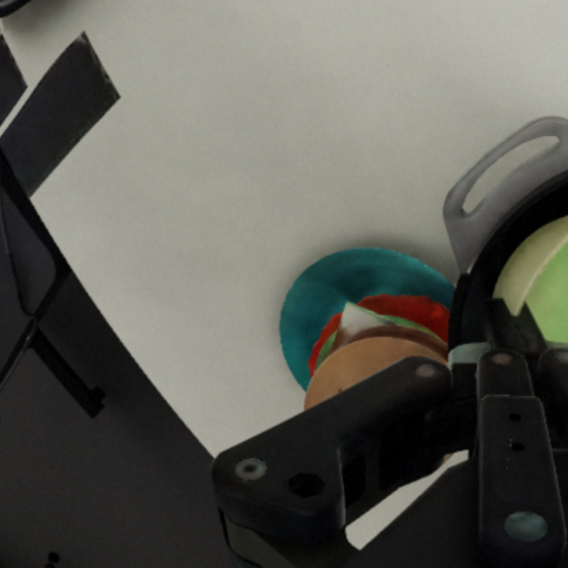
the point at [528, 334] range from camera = 13.0 centimetres.
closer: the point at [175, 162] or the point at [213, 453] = The point at [175, 162].
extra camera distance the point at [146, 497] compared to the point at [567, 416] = 160.0 centimetres.
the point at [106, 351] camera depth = 150.0 centimetres.
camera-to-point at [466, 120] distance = 21.5 centimetres.
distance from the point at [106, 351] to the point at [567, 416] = 152.3 centimetres.
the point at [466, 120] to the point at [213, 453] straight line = 25.6 centimetres.
